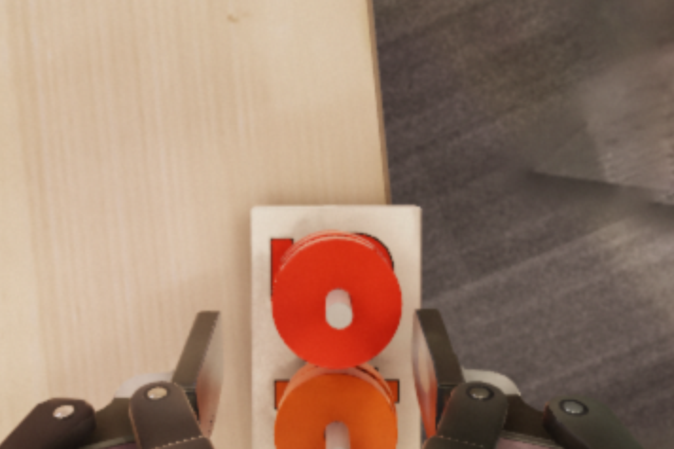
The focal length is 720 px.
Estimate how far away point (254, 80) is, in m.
0.242
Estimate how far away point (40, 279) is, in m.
0.245
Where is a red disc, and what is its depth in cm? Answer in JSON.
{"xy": [303, 340], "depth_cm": 20.1}
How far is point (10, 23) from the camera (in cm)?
24.2
